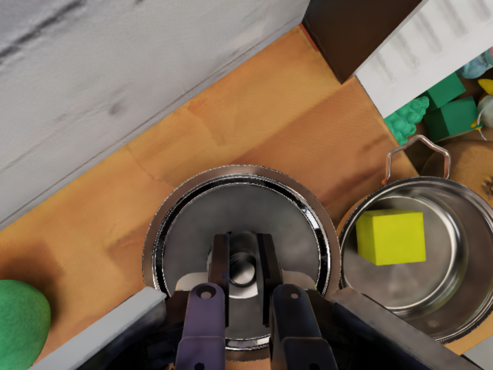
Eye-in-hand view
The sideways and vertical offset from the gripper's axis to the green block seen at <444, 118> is 0.188 m to the right and 0.041 m up.
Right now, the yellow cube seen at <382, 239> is 0.088 m from the gripper tips.
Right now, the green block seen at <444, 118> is 0.248 m from the gripper tips.
